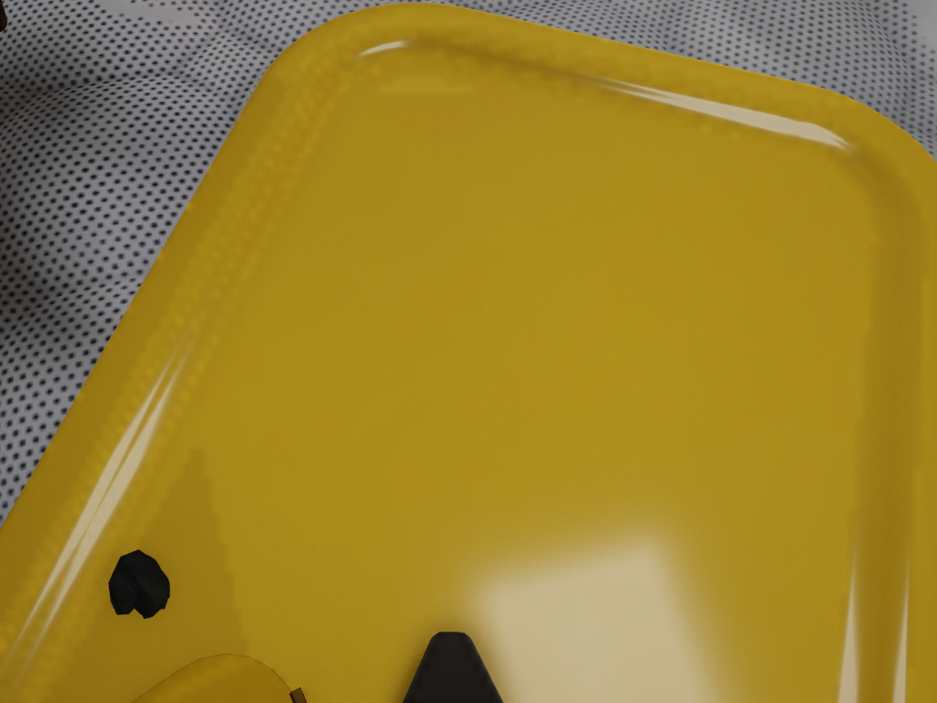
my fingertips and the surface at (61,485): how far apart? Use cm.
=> 6.5
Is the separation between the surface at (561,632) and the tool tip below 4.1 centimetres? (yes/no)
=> yes
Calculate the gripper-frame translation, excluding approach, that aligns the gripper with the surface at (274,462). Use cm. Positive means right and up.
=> (-2.8, 1.5)
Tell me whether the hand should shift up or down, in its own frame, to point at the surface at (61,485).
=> up
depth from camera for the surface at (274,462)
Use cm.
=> 12.6
